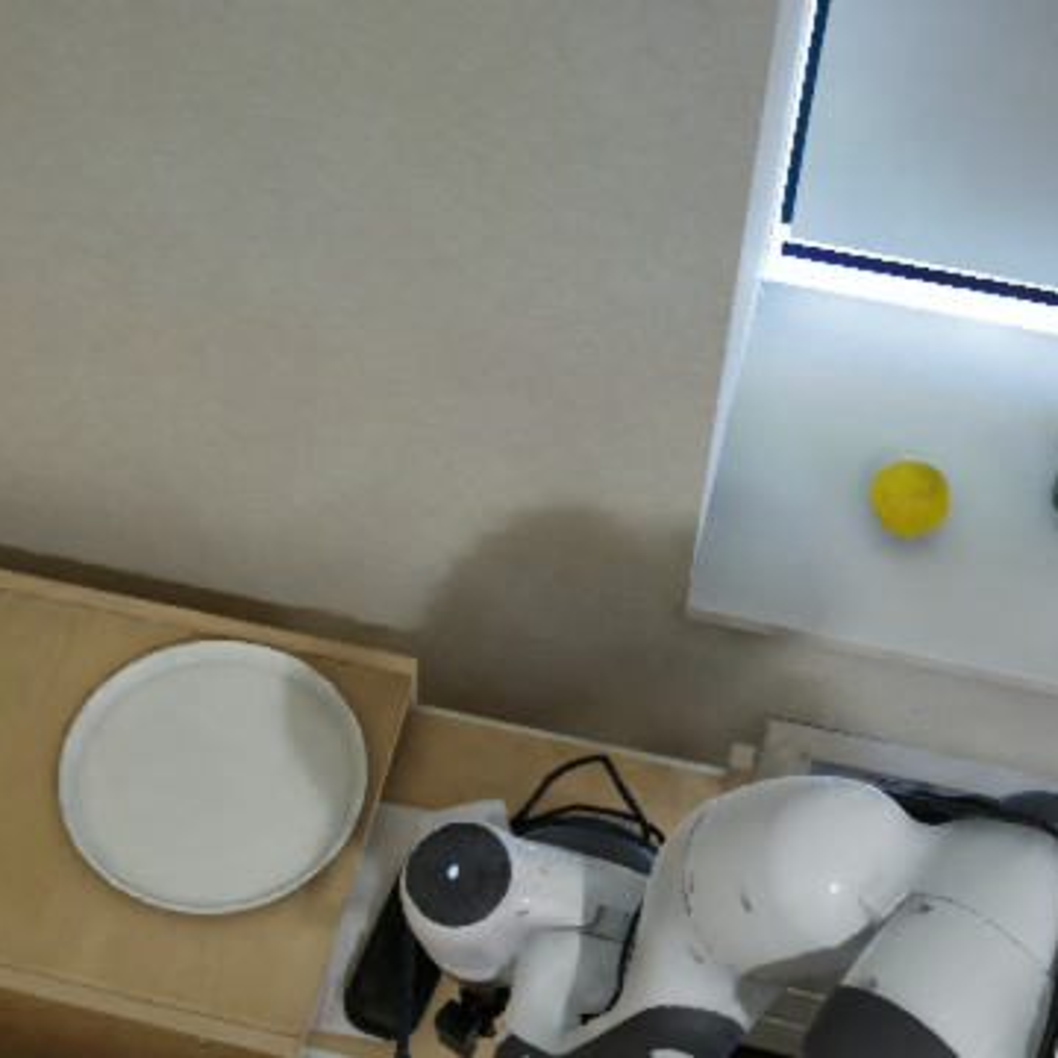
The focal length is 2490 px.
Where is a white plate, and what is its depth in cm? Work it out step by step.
Location: (274, 774)
Edges: (58, 777), (367, 777)
Size in the image = 367 - 58 = 309 px
Real size: about 26.4 cm
Distance = focal length * real size / size in the image = 2490 * 26.4 / 309 = 212.7 cm
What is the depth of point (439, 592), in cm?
229.2
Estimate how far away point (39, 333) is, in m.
2.140
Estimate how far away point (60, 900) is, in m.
2.076
